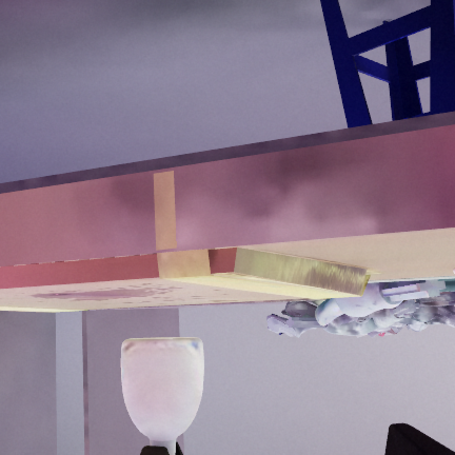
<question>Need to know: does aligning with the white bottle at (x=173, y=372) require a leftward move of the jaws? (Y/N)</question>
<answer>N</answer>
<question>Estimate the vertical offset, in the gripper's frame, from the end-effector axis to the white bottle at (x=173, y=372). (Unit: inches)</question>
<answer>You'd move 5.6 inches down.</answer>
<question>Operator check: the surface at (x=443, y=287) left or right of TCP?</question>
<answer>For the surface at (x=443, y=287), it's right.</answer>
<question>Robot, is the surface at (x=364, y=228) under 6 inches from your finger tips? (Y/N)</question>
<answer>Y</answer>
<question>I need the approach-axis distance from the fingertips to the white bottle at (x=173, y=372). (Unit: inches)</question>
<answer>8.6 inches or so.</answer>
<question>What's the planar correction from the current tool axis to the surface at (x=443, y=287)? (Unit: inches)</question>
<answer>The gripper should go 8.9 inches right and 6.0 inches down.</answer>
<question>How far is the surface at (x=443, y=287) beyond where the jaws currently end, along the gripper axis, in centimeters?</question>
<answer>It's 33.2 centimeters.</answer>
